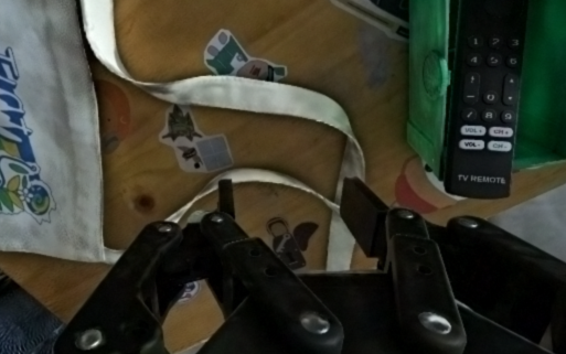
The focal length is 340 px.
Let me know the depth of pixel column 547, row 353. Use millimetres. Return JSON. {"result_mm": 84}
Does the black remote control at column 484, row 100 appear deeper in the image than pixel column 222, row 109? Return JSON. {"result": false}
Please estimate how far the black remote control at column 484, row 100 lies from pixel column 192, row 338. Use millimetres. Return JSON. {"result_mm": 365}
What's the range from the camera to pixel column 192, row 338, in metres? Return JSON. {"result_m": 0.386}
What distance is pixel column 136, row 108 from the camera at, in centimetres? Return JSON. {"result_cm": 26.7}
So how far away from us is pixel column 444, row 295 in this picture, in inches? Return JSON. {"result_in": 3.4}
